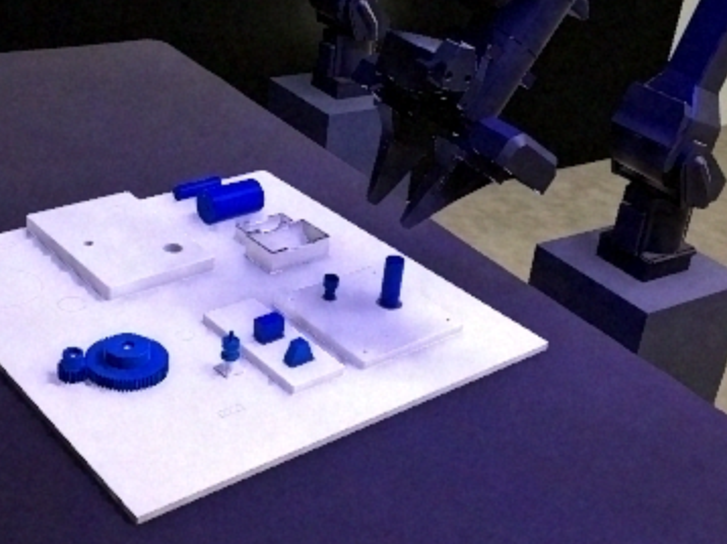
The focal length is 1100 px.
### Depth of the white task board at 265,406 from the viewer in mm? Use a full sentence.
Looking through the camera, the white task board at 265,406 is about 783 mm away.

### Depth of the large blue cylinder at 238,206 from the viewer in mm? Use a full sentence.
Looking through the camera, the large blue cylinder at 238,206 is about 1019 mm away.

### Depth of the spot at pixel 719,317 from the viewer in mm? Use a full sentence.
Looking through the camera, the spot at pixel 719,317 is about 1056 mm away.

### Depth of the spot at pixel 679,285 from the viewer in mm? Use a full sentence.
Looking through the camera, the spot at pixel 679,285 is about 1036 mm away.

### Depth of the spot at pixel 275,110 from the viewer in mm? Use a full sentence.
Looking through the camera, the spot at pixel 275,110 is about 1427 mm away.

### Depth of the spot at pixel 133,248 from the viewer in mm? Use a full sentence.
Looking through the camera, the spot at pixel 133,248 is about 936 mm away.

### Which one is closer up, the spot at pixel 195,240 or the spot at pixel 417,463? Use a full sentence.
The nearer to the camera, of the spot at pixel 195,240 and the spot at pixel 417,463, is the spot at pixel 417,463.

### At what distance from the camera does the spot at pixel 106,258 appear in mm? Use a full sentence.
From the viewpoint of this photo, the spot at pixel 106,258 is 915 mm away.

